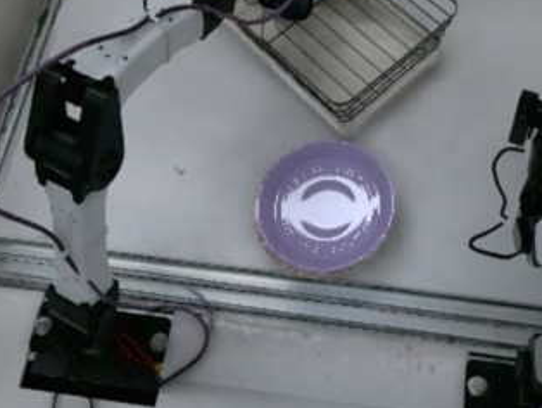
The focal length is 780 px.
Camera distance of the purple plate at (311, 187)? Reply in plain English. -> Around 1165 mm.
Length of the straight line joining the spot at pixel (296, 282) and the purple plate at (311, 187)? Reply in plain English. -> My estimate is 140 mm.
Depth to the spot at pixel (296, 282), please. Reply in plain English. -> 1162 mm, roughly.
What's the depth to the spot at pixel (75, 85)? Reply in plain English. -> It's 833 mm away.
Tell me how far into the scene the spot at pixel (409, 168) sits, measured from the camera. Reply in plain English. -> Estimated at 1188 mm.
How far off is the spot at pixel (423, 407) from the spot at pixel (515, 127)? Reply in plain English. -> The distance is about 395 mm.
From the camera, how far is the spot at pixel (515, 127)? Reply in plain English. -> Roughly 1069 mm.
